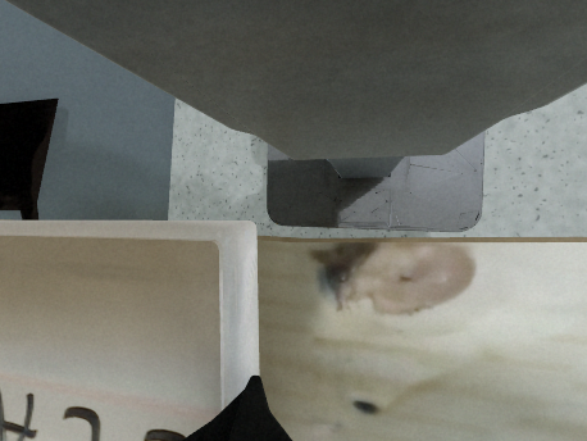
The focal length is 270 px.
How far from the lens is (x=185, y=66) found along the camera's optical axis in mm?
93

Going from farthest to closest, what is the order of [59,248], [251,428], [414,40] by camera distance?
[59,248] → [414,40] → [251,428]

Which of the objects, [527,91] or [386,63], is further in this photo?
[527,91]

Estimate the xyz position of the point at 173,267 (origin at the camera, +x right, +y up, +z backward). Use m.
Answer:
(-0.040, -0.016, -0.089)

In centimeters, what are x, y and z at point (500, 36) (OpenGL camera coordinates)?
(6.0, 5.3, -7.7)

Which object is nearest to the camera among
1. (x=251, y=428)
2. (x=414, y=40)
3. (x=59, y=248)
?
(x=251, y=428)

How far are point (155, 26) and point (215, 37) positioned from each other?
16 mm

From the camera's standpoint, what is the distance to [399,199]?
24.81 inches

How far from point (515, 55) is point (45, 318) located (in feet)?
0.644

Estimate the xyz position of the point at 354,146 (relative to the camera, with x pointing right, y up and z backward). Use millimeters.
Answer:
(51, 63, -225)

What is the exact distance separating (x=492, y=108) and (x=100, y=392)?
0.698 feet

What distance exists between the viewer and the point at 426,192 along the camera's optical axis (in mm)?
613

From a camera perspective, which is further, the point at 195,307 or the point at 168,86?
the point at 168,86

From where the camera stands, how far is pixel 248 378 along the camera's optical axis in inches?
3.66

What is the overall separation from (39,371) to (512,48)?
20.8 centimetres

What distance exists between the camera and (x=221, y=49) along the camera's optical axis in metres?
0.083

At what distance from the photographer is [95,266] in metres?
0.097

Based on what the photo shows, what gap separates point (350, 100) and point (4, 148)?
76.5 cm

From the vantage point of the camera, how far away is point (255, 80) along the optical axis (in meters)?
0.104

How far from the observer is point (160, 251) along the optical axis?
0.294 ft

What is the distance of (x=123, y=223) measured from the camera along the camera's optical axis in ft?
0.331

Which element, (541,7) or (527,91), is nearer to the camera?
(541,7)

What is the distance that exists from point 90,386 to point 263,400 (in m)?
0.076
